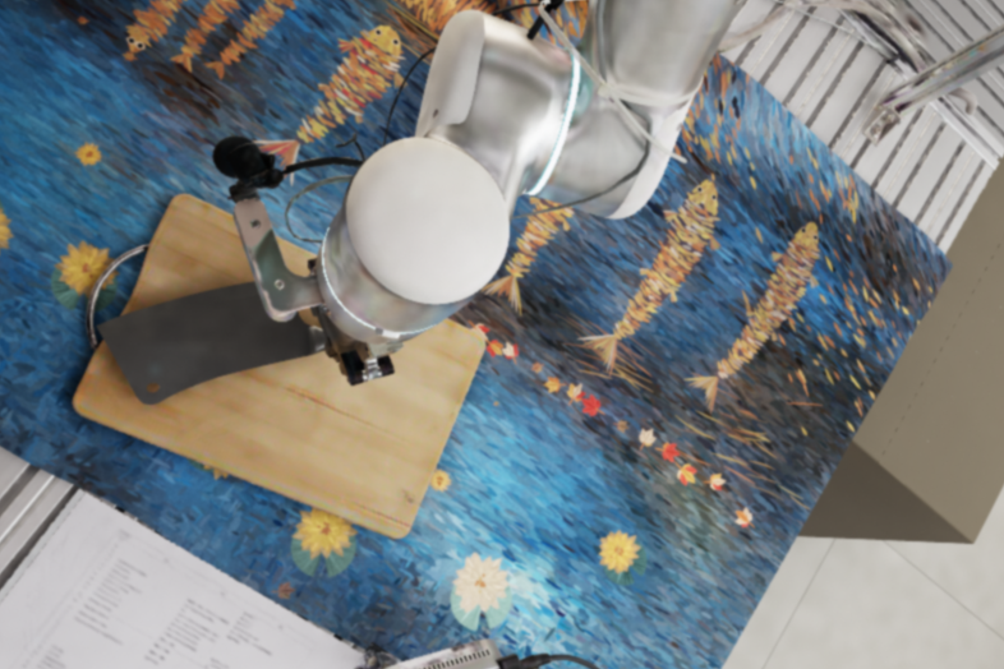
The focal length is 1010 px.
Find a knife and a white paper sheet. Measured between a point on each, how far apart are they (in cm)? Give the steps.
Knife: pixel (182, 361), depth: about 94.3 cm
White paper sheet: pixel (147, 647), depth: about 95.4 cm
Difference in the image plane: about 27.2 cm
Depth difference = 95.4 - 94.3 = 1.1 cm
Straight-line distance = sqrt(difference in the image plane^2 + depth difference^2) = sqrt(27.2^2 + 1.1^2) = 27.2 cm
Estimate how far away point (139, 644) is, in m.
0.952
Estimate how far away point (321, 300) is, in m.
0.712
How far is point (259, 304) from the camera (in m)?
0.970
